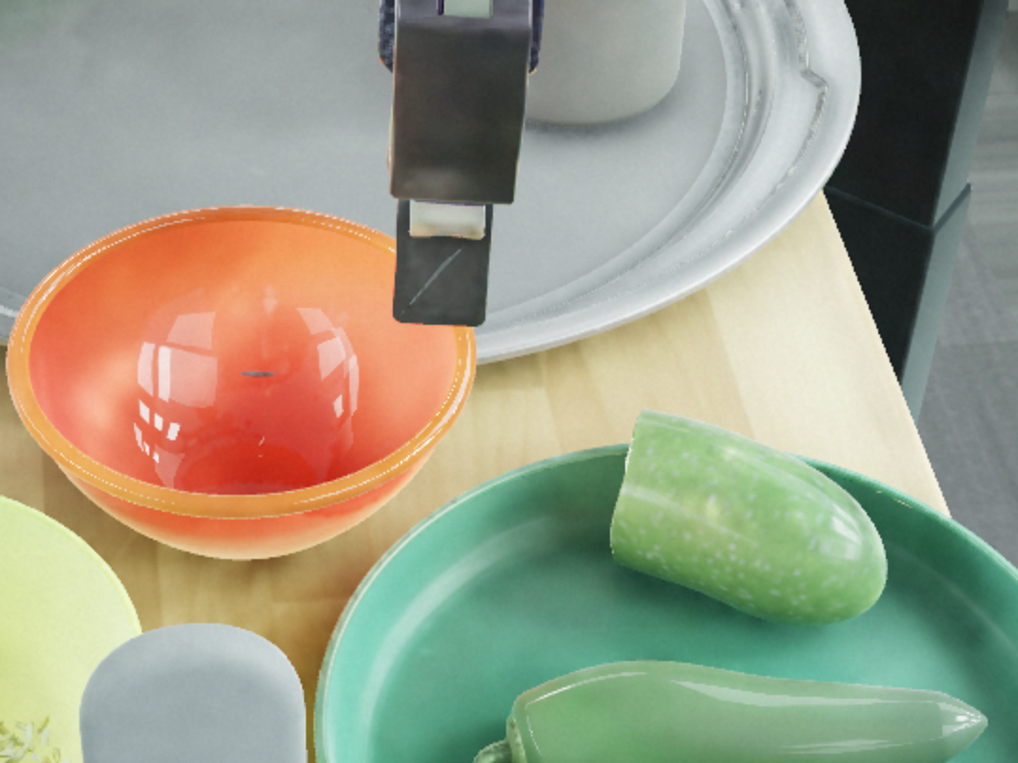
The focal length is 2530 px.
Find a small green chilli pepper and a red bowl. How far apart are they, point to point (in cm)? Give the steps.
Small green chilli pepper: at (595, 731), depth ≈ 57.0 cm
Red bowl: at (310, 301), depth ≈ 66.4 cm
Offset across the image ≈ 12.7 cm
Depth offset = 66.4 - 57.0 = 9.4 cm
Total distance = √(offset across the image² + depth offset²) = √(12.7² + 9.4²) = 15.8 cm
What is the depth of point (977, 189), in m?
2.035
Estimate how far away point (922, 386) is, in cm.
131.0
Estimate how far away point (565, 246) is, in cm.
73.4
